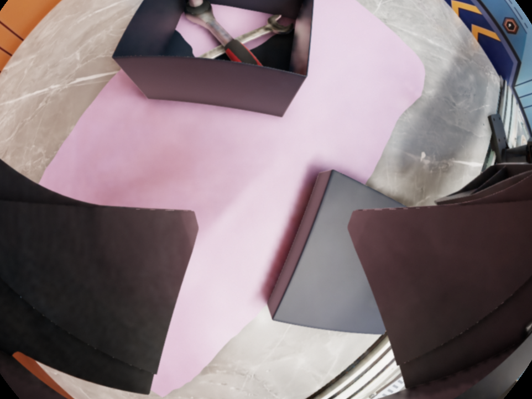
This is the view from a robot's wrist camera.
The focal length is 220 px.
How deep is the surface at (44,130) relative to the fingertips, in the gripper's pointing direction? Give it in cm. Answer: Still 9.6 cm.
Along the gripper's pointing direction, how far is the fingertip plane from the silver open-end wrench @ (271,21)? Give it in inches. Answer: The silver open-end wrench @ (271,21): 6.8 in.
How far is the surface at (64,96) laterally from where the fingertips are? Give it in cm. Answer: Roughly 22.9 cm left for the surface at (64,96).
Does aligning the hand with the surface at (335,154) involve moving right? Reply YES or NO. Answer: YES.
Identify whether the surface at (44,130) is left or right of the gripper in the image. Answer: Left, that's it.
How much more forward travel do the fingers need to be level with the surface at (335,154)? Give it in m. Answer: That'd be 0.100 m.
